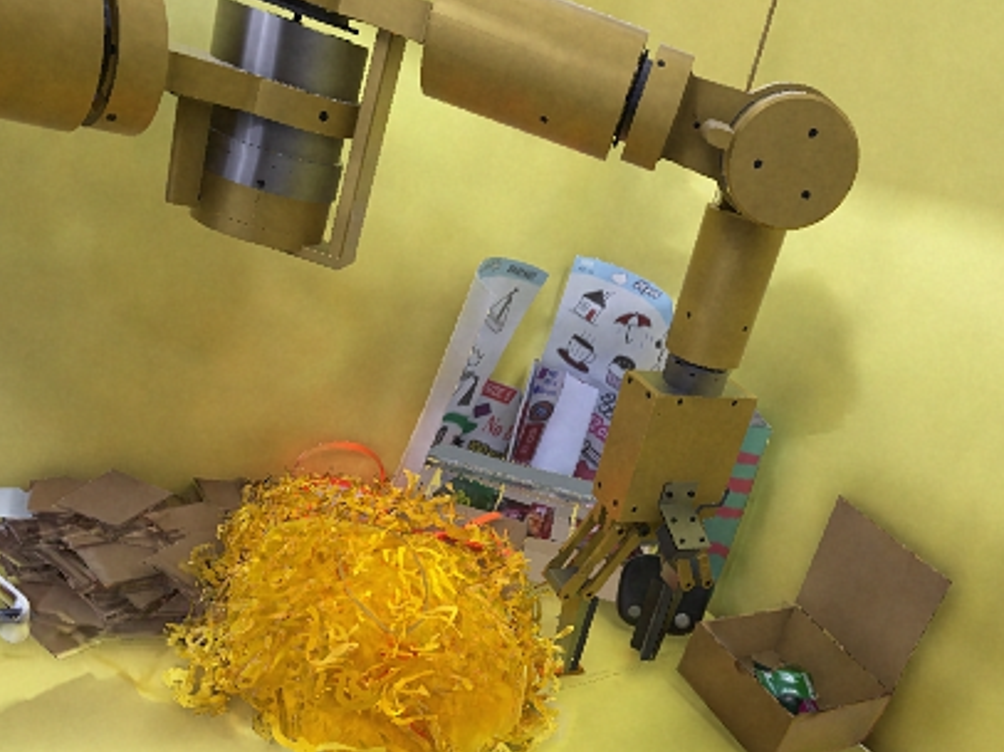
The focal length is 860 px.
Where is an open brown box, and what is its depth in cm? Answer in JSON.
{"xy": [869, 567], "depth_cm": 65.1}
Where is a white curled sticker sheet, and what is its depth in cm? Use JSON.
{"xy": [495, 315], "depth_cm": 75.9}
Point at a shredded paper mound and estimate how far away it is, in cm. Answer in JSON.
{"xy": [349, 696], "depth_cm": 51.6}
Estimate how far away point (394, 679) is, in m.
0.529
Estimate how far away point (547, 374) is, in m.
0.845
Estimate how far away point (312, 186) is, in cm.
46.5
